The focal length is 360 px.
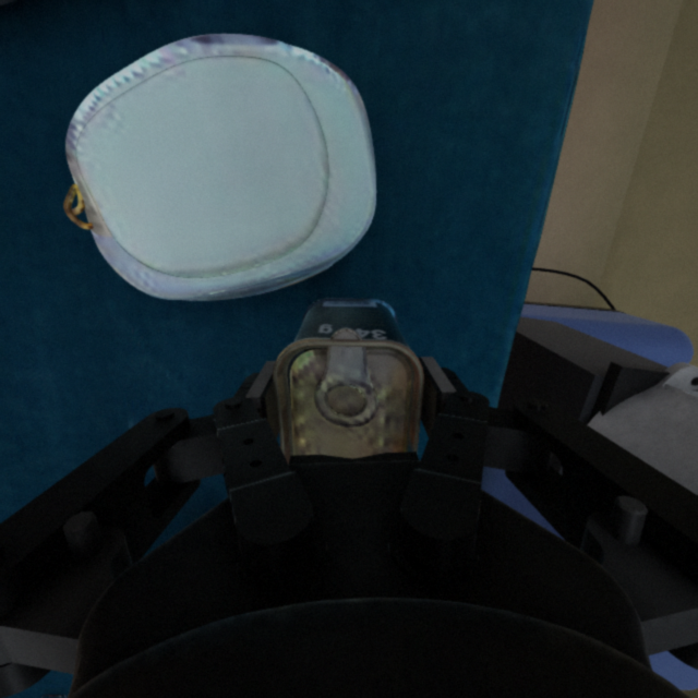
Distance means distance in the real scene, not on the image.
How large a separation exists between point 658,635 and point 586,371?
0.349 m

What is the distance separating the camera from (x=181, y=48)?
0.589 ft

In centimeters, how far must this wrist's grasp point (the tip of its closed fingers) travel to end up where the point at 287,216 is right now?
10.5

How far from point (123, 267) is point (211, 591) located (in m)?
0.210

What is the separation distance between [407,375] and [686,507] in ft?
0.267

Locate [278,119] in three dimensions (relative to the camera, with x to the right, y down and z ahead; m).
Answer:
(-0.036, -0.118, 0.186)

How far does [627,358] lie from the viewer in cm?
43.3

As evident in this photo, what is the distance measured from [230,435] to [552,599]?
0.223 feet

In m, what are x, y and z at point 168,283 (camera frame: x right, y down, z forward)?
(-0.107, -0.039, 0.213)

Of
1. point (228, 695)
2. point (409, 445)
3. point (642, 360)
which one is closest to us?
point (228, 695)

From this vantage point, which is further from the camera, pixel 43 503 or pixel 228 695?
pixel 43 503

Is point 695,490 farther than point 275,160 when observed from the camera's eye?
Yes

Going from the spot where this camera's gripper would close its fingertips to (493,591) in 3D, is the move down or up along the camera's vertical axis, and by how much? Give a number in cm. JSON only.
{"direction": "down", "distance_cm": 2.2}

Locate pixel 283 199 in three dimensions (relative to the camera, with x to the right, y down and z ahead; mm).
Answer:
(-36, -82, 197)

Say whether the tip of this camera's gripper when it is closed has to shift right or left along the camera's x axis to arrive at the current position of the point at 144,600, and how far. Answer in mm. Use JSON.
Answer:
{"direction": "left", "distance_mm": 31}

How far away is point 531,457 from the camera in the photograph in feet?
0.341

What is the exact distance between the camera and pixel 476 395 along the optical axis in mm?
110

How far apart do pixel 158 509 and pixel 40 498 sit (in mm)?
29

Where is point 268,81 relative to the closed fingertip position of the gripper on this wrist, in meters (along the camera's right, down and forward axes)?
(-0.041, -0.149, 0.028)

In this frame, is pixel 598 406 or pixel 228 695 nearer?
pixel 228 695

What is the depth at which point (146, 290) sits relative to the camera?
220mm

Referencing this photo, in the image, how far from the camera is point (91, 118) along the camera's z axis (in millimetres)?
186

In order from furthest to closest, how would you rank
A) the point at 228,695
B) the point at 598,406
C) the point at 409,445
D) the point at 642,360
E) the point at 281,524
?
the point at 642,360 > the point at 598,406 > the point at 409,445 > the point at 281,524 > the point at 228,695

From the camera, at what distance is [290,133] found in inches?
7.41

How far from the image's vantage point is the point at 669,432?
0.964ft

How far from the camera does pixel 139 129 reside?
18.6 cm
